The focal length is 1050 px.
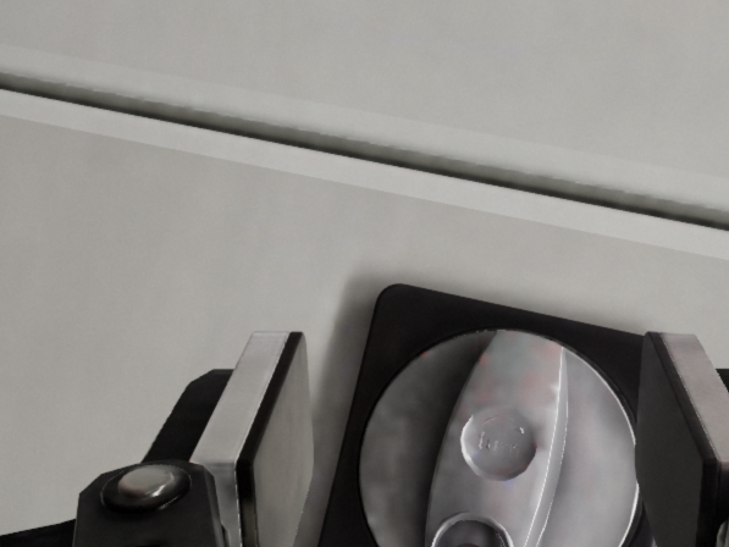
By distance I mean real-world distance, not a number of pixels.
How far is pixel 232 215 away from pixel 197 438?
0.638 feet

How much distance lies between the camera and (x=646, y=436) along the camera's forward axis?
0.429 ft

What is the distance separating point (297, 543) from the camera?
0.948ft

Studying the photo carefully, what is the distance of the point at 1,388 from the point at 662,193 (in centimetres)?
19.8

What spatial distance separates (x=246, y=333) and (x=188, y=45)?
0.09m

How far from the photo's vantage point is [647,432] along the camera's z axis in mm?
130

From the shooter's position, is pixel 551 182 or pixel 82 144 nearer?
pixel 551 182

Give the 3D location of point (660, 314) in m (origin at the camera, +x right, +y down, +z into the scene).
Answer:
(0.079, 0.011, 0.273)

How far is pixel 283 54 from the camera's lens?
314 mm

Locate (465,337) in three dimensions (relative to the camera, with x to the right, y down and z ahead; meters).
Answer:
(0.027, 0.017, 0.279)

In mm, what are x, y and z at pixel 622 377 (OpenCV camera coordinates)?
(67, 27, 269)

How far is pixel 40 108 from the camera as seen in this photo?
32.8 cm

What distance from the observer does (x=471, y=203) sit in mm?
291

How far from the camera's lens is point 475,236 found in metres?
0.29

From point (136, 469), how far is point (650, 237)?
205mm

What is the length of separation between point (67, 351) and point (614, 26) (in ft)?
0.60

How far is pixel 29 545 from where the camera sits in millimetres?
99

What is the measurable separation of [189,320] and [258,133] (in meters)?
0.07

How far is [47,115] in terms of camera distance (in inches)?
12.89
